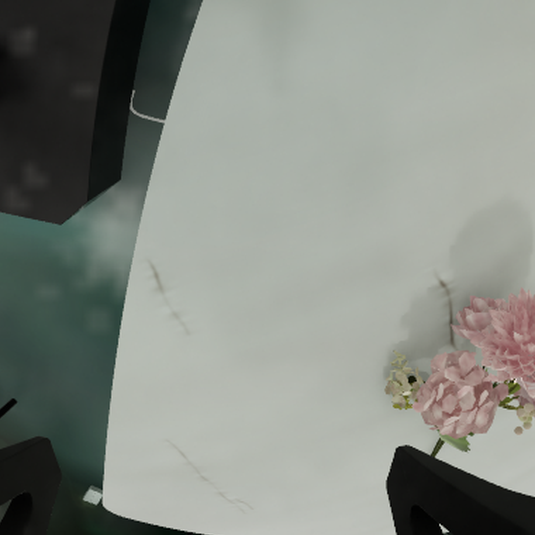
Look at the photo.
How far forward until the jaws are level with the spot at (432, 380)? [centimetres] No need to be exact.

Approximately 11 cm.

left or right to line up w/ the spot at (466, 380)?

Right.

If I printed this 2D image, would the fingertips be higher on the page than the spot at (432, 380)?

No.

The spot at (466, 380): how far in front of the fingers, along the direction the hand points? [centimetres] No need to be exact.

Approximately 9 cm.

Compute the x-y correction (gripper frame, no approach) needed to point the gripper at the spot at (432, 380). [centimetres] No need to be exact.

Right 12 cm, then down 5 cm.

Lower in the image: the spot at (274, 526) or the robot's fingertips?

The spot at (274, 526).

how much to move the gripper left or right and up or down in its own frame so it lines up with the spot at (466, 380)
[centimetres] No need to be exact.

Right 13 cm, then down 4 cm.

